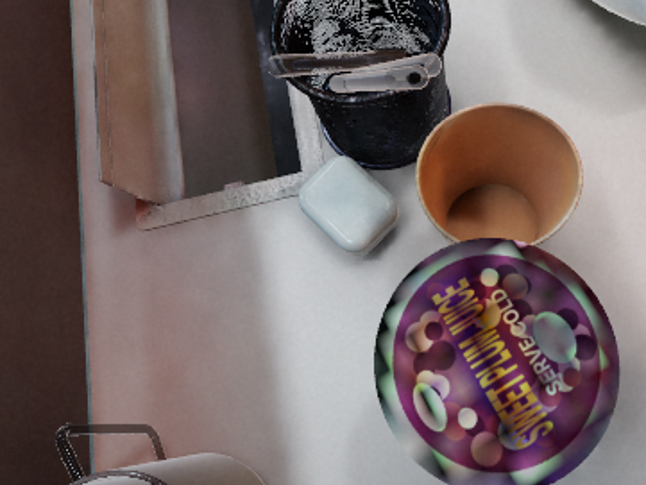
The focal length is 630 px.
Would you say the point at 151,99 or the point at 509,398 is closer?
the point at 509,398

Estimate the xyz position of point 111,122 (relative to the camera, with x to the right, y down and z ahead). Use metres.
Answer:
(-0.122, -0.072, 0.392)

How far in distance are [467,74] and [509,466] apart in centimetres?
25.3

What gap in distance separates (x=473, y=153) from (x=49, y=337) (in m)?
0.239

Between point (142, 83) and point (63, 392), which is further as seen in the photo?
point (142, 83)

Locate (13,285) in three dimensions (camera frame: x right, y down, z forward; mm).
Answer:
(-146, 19, 332)

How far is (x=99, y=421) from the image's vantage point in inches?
15.46

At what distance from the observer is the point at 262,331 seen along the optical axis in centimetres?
38.4

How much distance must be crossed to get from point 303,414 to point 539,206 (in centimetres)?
17.7

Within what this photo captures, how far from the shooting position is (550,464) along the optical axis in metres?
0.228

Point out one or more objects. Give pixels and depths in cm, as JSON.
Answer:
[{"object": "black mesh pen holder", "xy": [362, 122], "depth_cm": 33.2}, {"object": "purple container", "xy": [480, 321], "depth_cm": 24.5}, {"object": "small case", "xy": [331, 204], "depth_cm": 37.2}, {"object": "brown paper cup", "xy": [501, 188], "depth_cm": 36.6}]

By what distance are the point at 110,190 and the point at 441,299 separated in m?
0.261

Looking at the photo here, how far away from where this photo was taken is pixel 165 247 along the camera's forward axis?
41.1 centimetres

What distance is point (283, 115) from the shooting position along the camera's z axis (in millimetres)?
418

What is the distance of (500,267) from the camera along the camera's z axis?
24.9 cm

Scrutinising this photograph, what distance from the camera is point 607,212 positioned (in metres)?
0.355

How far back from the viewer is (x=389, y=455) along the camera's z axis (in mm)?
351
